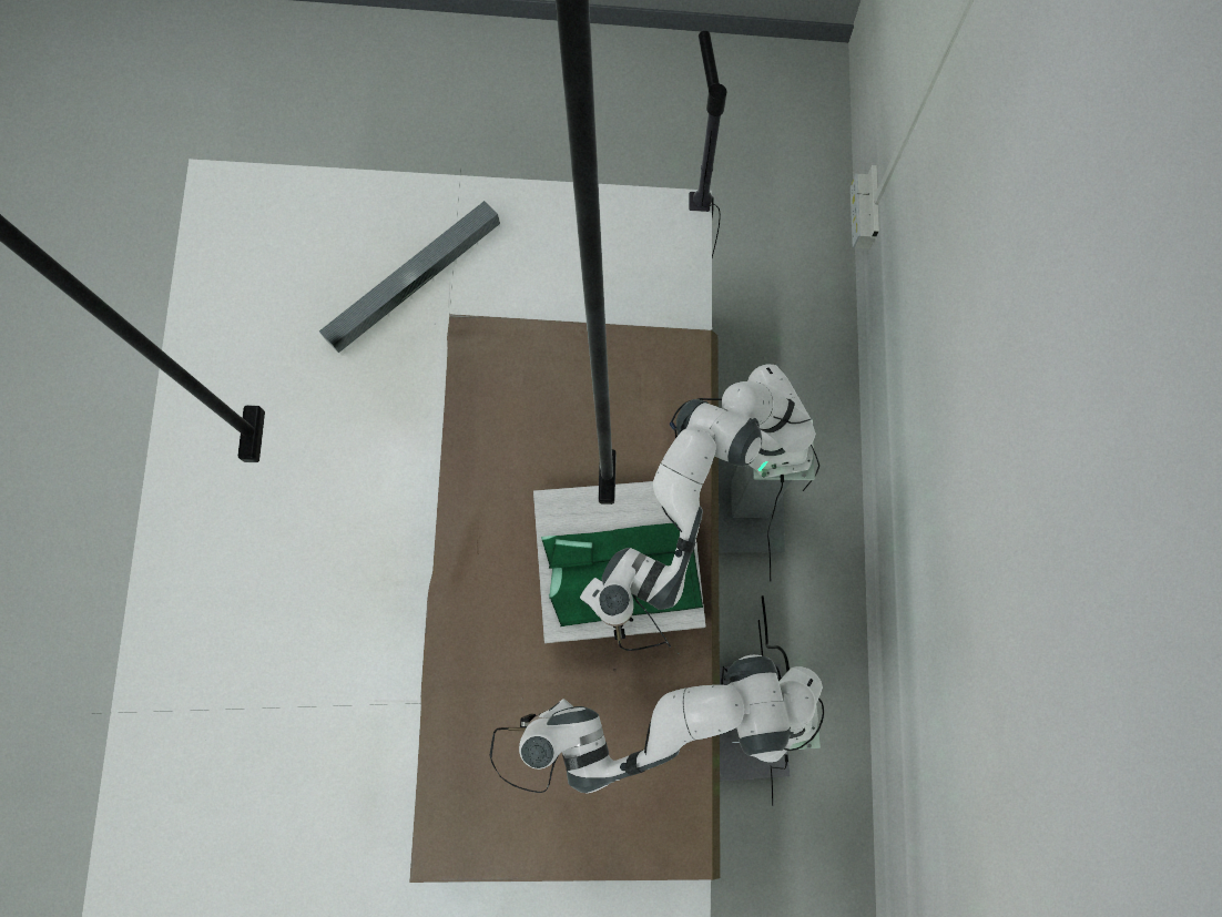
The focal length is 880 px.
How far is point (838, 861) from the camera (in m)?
3.107
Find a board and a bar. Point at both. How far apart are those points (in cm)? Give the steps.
Board: at (579, 509), depth ≈ 241.7 cm
Bar: at (366, 308), depth ≈ 252.2 cm
Gap in the image plane ≈ 85.1 cm
Depth gap = 252.2 - 241.7 = 10.5 cm
Distance = √(gap in the image plane² + depth gap²) = √(85.1² + 10.5²) = 85.7 cm
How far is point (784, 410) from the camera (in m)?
2.256
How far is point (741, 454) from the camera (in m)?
2.055
